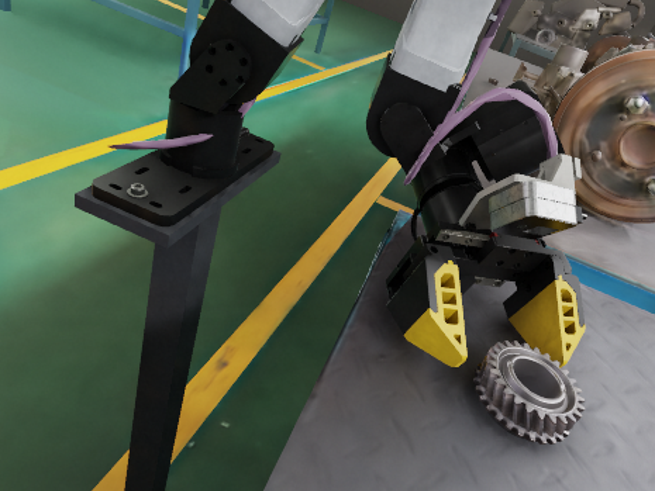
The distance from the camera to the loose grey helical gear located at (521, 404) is 0.290 m.
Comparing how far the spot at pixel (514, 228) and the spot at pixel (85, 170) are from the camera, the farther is the spot at pixel (85, 170).
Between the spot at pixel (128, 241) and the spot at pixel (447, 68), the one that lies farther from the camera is the spot at pixel (128, 241).
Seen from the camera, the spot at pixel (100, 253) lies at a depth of 1.378 m.
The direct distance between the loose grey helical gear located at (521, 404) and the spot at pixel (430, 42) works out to 0.253 m.
